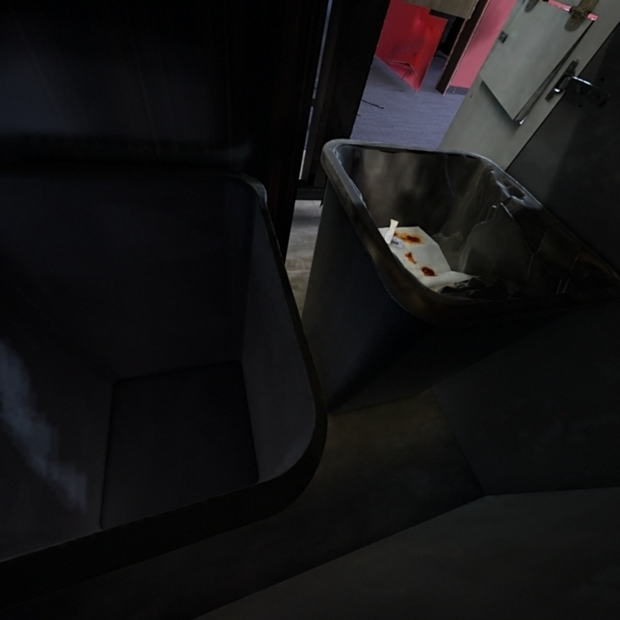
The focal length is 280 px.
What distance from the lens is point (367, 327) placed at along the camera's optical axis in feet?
1.47

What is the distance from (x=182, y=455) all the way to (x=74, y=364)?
300mm

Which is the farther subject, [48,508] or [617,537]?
[48,508]

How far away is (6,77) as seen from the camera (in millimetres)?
292

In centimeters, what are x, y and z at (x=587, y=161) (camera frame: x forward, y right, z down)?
(45.9, 45.4, -24.3)

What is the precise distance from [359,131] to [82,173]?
202.1 centimetres

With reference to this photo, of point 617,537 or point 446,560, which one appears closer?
point 617,537

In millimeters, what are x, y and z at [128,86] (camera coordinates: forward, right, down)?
(322, -209, -257)

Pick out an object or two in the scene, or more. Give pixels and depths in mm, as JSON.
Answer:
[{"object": "trash bin", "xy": [545, 268], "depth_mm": 472}]

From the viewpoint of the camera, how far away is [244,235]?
0.46m

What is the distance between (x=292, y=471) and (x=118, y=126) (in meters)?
0.44

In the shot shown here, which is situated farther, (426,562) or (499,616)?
(426,562)

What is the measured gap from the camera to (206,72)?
33.1 centimetres

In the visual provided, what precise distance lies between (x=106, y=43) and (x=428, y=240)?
603 millimetres

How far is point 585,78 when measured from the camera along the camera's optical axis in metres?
0.45

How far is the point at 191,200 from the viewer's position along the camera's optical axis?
40.6 cm

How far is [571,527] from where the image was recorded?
1.230 ft

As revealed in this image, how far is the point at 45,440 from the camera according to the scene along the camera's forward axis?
44.9cm
